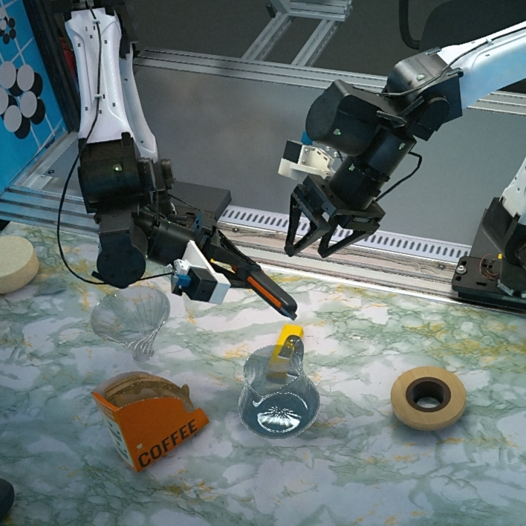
How far should the jaws open to grab the clear jug, in feet? Just the number.
0.3
Check whether the wooden dripper stand ring measures more than 0.2 feet from side to side.
yes
Now find how far the wooden dripper stand ring at (429, 419) is from the clear jug at (284, 382). In feet, please. Just the number.
0.7
